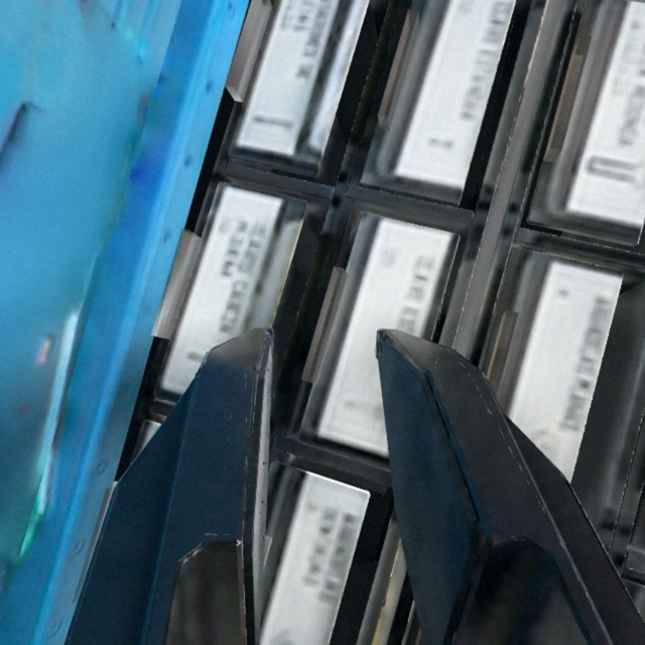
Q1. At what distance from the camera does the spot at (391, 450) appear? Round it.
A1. 9 centimetres

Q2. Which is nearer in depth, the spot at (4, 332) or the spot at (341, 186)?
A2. the spot at (4, 332)

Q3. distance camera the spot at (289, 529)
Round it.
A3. 11 centimetres

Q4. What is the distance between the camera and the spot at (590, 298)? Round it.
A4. 11 centimetres

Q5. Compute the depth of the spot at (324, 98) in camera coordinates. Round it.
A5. 12 centimetres

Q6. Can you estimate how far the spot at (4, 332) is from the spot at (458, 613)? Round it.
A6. 8 centimetres

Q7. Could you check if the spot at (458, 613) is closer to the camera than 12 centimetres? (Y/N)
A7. Y

